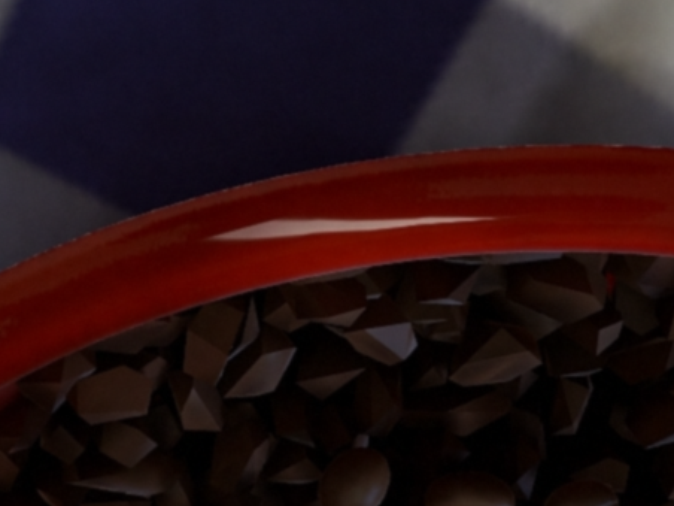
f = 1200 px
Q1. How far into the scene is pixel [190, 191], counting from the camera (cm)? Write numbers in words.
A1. Thirteen centimetres

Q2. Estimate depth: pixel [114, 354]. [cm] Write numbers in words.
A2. Twelve centimetres

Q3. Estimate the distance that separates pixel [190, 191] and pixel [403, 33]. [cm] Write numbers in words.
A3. Three centimetres

